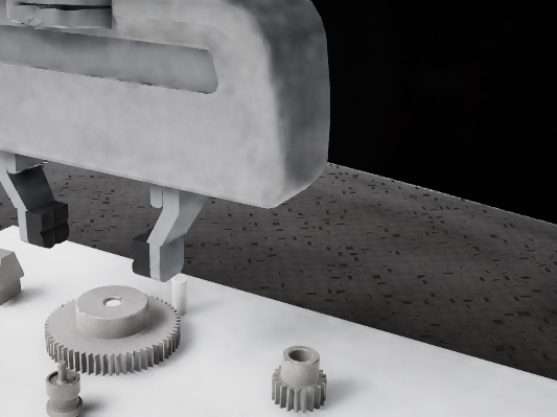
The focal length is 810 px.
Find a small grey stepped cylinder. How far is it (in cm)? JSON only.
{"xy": [69, 381], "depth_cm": 32.4}
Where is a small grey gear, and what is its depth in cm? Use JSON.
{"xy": [289, 391], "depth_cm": 32.8}
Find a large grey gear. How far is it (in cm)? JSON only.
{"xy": [102, 338], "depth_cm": 36.3}
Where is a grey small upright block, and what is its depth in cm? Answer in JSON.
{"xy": [8, 282], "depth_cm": 41.2}
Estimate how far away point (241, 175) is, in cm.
28.5
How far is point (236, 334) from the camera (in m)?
0.389
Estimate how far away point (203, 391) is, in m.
0.344
